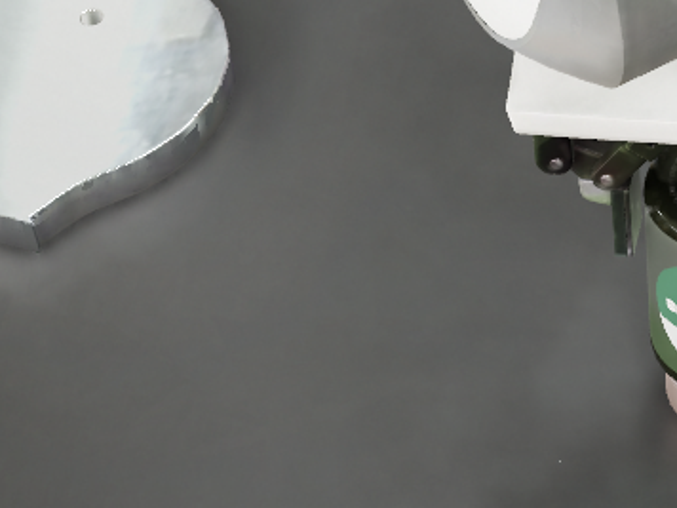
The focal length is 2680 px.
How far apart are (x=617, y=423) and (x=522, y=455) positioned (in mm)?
40

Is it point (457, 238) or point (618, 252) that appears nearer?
point (618, 252)

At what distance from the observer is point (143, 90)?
1.182 meters

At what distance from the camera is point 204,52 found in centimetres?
119.5

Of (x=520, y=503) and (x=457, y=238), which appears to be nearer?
(x=520, y=503)

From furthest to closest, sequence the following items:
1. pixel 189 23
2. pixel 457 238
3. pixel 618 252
pixel 189 23 → pixel 457 238 → pixel 618 252

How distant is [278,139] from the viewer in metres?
1.179

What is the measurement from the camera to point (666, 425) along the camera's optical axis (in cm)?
104.4

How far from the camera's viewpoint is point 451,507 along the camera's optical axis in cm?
102.9

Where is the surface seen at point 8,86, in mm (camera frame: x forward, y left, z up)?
(1194, 146, 74)

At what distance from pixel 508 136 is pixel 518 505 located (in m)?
0.202

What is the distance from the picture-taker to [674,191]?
0.970m

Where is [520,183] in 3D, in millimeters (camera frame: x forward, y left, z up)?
(1144, -77, 30)

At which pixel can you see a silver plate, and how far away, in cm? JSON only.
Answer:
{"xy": [84, 59], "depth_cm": 120.1}

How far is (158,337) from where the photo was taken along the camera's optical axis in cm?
110.7

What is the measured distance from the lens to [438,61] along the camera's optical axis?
1201 millimetres

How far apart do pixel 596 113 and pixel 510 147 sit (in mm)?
340

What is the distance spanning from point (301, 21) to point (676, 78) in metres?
0.433
